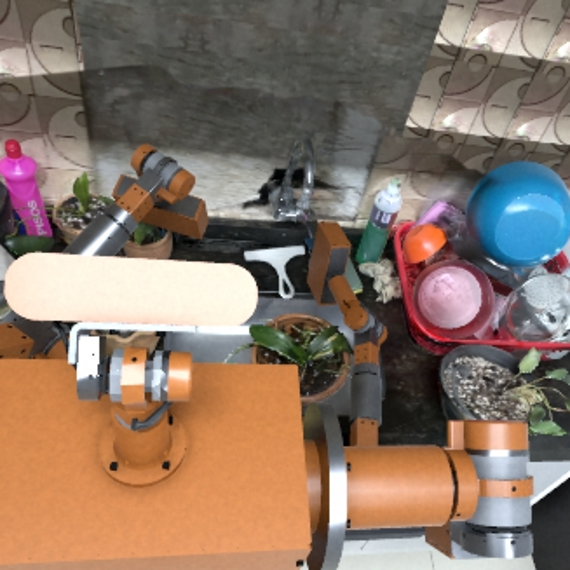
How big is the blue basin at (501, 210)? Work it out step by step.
Actual size ≈ 21.0 cm
Edge pixels: (484, 251), (559, 177)
Apparent size = √((559 - 484)² + (251 - 177)²) = 105 px
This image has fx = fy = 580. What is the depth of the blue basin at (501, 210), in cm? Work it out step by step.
Distance = focal length · actual size / apparent size = 580 · 21.0 / 105 = 116.0 cm
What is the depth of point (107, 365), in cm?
38.9
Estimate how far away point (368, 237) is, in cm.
139.0
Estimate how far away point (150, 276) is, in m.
0.378
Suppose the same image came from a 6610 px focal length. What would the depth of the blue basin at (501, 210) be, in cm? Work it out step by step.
Distance = focal length · actual size / apparent size = 6610 · 21.0 / 105 = 1322.0 cm
